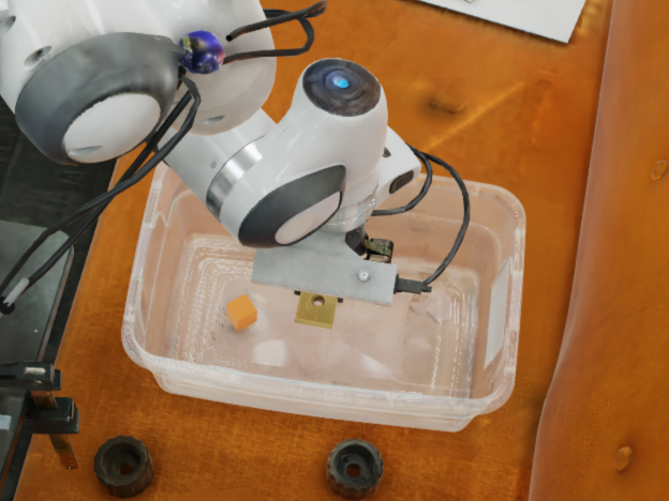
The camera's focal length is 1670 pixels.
### Give me the direct distance from the spot at x=259, y=274 to the black hollow cylinder @ x=114, y=460. Roughly is fine.
0.3 meters

### Quick check: how far is the spot at x=255, y=459 from the spot at x=629, y=199? Roughly is fine.
0.5 meters

### How far does the black hollow cylinder @ x=114, y=460 lie from the point of view of this shot? Roughly is fine.
1.8 meters

### Camera-to-spot at x=407, y=76 range? Roughly is fine.
2.1 meters

### Would you say the spot at x=208, y=97 is behind the spot at x=259, y=274, depth-wise, from the camera's view? Reply YES or NO.
NO

